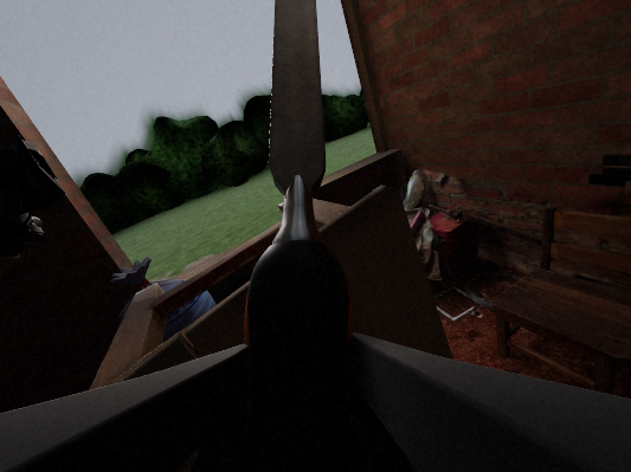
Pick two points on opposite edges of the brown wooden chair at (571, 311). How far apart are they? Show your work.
Actual size ≈ 59.4 cm
Edges: (552, 369), (605, 214)
Apparent size = √((605 − 552)² + (369 − 214)²) = 164 px
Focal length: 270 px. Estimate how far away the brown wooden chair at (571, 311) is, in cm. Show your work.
Distance = focal length × actual size / apparent size = 270 × 59.4 / 164 = 97.8 cm
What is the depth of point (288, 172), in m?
0.084
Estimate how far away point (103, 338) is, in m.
1.532
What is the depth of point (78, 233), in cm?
136.4
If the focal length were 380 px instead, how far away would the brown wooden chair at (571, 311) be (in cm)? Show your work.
Distance = focal length × actual size / apparent size = 380 × 59.4 / 164 = 137.6 cm
